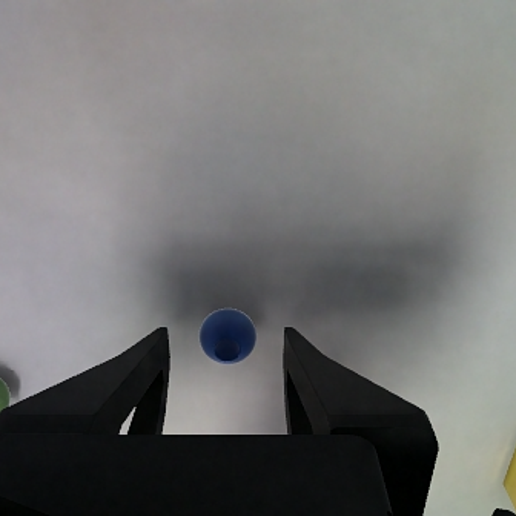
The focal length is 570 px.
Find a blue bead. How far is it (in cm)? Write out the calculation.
Position in the image: (217, 330)
Edges: (200, 336), (256, 336)
Size in pixels = 256 - 200 = 56 px
Physical size: about 1.8 cm
Distance = focal length * physical size / size in pixels = 570 * 1.8 / 56 = 18.3 cm
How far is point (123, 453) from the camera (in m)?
0.098
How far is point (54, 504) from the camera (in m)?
0.092
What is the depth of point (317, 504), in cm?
8.8
